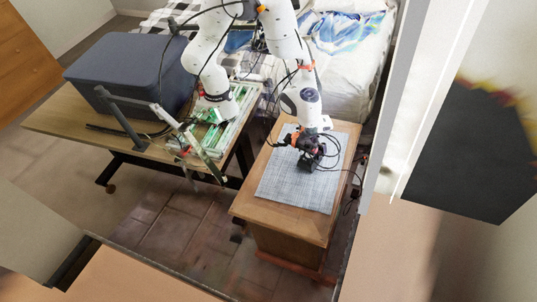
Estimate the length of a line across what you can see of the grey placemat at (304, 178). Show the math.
Physical span ≈ 33.1 cm
Edge pixels: (265, 168), (337, 187)
Span in the image = sqrt((337 - 265)^2 + (187 - 168)^2) = 74 px
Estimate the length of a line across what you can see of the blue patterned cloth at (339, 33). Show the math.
Physical span ≈ 40.2 cm
Edge pixels: (315, 35), (378, 30)
Span in the image = sqrt((378 - 315)^2 + (35 - 30)^2) = 63 px
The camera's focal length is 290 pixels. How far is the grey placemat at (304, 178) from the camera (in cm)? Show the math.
Distance = focal length * physical span / span in the image = 290 * 33.1 / 74 = 129.7 cm
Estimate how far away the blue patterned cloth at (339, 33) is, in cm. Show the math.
Distance = focal length * physical span / span in the image = 290 * 40.2 / 63 = 185.0 cm
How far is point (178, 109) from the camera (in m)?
1.48
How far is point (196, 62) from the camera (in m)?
1.06
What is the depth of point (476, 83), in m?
0.64
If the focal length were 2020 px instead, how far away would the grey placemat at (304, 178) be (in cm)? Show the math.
Distance = focal length * physical span / span in the image = 2020 * 33.1 / 74 = 903.5 cm
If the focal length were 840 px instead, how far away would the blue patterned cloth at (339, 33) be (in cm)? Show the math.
Distance = focal length * physical span / span in the image = 840 * 40.2 / 63 = 536.0 cm
